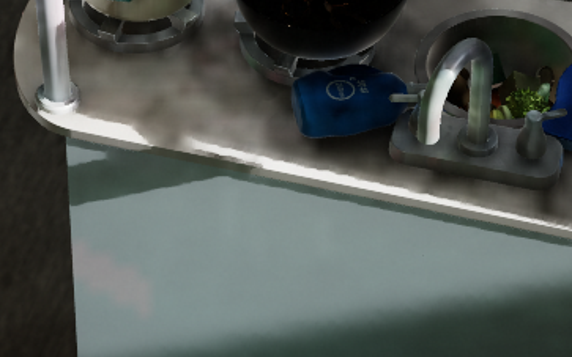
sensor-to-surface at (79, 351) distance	288 cm.
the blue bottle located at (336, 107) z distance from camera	263 cm.
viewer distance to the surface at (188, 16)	273 cm.
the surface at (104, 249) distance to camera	277 cm.
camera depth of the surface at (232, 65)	273 cm.
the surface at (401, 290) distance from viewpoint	270 cm.
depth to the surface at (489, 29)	279 cm.
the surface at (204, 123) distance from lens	267 cm.
